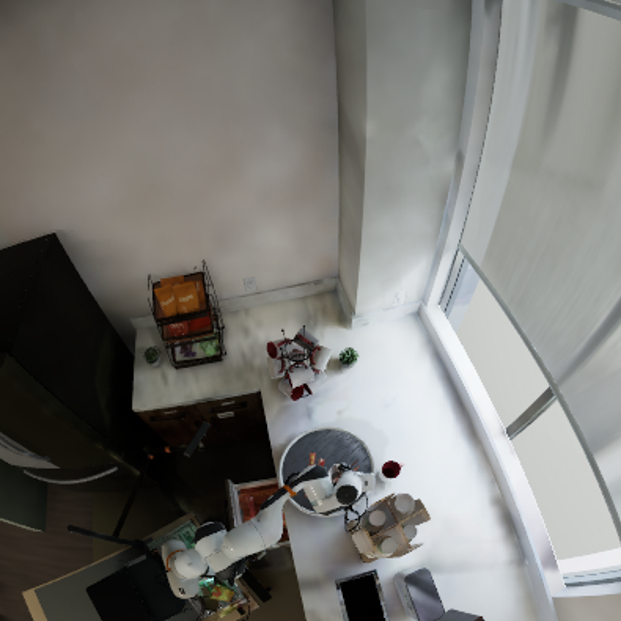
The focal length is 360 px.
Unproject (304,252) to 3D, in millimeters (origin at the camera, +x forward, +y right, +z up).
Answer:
(2056, -35, 333)

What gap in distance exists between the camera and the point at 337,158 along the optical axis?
1.64 metres

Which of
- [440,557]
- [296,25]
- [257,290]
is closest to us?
[296,25]

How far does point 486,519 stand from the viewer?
1.41 m

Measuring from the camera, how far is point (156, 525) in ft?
6.95

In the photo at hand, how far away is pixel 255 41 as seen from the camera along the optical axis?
1.12 m

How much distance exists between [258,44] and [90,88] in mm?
711

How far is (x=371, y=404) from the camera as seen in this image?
6.032 ft

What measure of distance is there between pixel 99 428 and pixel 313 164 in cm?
172.7

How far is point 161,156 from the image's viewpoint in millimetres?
1392

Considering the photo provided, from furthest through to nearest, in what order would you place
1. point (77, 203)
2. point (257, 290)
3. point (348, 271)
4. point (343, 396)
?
point (257, 290)
point (348, 271)
point (343, 396)
point (77, 203)

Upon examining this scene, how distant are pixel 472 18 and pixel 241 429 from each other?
99.97 inches

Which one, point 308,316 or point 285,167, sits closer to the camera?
point 285,167

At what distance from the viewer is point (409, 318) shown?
2.18 m

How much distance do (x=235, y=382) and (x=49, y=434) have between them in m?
1.03

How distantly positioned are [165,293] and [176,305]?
0.298ft

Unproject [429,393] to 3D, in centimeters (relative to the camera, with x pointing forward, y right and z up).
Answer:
(185.9, 64.8, -45.4)

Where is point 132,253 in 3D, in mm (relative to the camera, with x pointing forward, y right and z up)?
(1745, -943, 292)

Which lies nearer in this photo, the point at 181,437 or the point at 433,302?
the point at 433,302

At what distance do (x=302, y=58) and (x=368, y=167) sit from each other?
1.759 ft

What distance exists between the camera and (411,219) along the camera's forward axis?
5.304 ft

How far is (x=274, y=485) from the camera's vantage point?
170.0 centimetres

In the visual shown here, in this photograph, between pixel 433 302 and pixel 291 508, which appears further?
pixel 433 302
